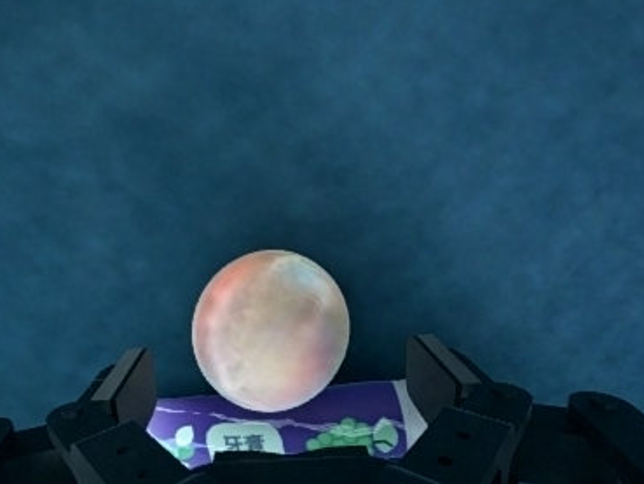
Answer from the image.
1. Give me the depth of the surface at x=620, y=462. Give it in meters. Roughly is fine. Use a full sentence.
From where the picture was taken, the surface at x=620, y=462 is about 0.09 meters away.
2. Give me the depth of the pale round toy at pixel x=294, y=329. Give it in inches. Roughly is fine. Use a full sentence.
From the lens, the pale round toy at pixel x=294, y=329 is about 6 inches away.
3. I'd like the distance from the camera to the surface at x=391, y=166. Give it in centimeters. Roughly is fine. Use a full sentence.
Along the camera's viewing axis, the surface at x=391, y=166 is 20 centimeters out.
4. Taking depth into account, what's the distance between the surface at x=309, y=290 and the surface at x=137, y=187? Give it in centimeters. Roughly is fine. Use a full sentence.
A straight line from the surface at x=309, y=290 to the surface at x=137, y=187 would be 9 centimeters long.
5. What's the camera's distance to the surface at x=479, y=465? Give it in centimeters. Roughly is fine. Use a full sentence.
From the lens, the surface at x=479, y=465 is about 7 centimeters away.
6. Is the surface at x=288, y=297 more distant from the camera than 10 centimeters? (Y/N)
Y
